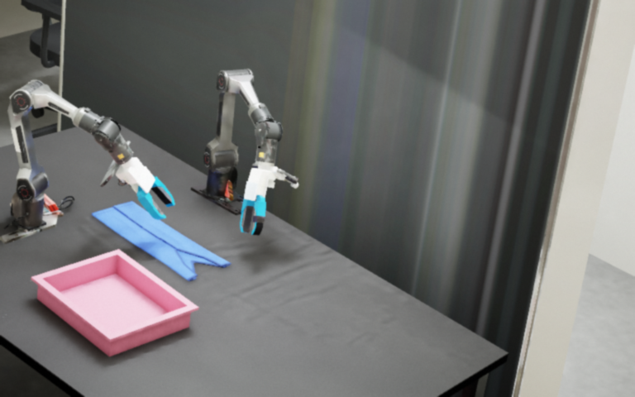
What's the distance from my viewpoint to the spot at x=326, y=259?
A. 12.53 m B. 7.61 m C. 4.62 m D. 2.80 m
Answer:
C
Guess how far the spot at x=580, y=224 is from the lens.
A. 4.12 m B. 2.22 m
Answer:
A
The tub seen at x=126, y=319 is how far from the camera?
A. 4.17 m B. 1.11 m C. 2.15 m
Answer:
A
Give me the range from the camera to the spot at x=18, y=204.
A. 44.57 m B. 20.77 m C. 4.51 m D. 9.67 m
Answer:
C
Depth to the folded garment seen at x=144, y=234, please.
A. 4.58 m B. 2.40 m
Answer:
A
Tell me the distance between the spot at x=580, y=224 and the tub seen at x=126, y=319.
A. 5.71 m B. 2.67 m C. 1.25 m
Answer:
C
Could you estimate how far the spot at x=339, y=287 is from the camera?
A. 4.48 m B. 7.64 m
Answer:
A
